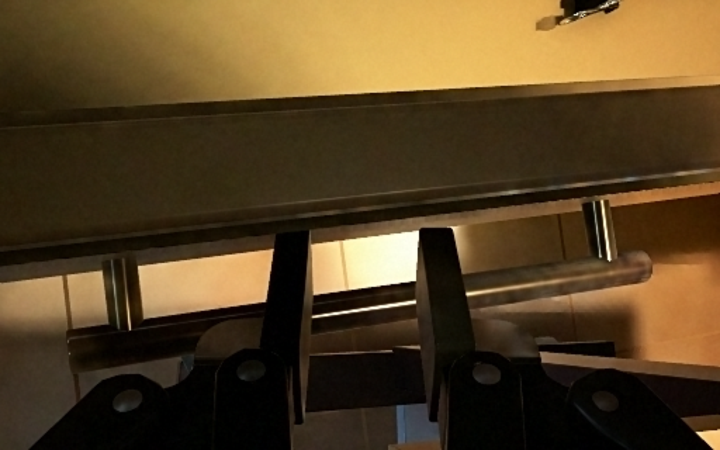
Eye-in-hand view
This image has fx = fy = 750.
From the lens, pixel (699,103) is about 14.7 cm away.
Between pixel (695,355) and pixel (173,436), the one lying at greater depth is pixel (695,355).
The camera depth at pixel (407,284) is 23.3 cm.
From the camera, pixel (477,249) is more distant than pixel (426,338) by 98.9 cm.
Pixel (542,2) appears at a camera distance of 35.7 cm.
